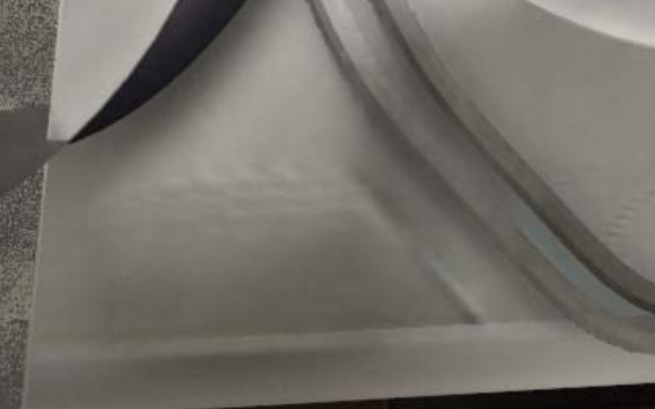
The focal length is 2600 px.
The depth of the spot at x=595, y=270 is 552 mm.
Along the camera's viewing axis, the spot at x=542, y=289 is 549 mm out.
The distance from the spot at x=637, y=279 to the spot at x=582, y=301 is 13 mm.
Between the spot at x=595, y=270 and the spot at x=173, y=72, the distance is 100 mm.
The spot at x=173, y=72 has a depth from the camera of 558 mm.
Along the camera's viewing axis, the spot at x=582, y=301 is 547 mm out.
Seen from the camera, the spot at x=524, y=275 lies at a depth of 550 mm.
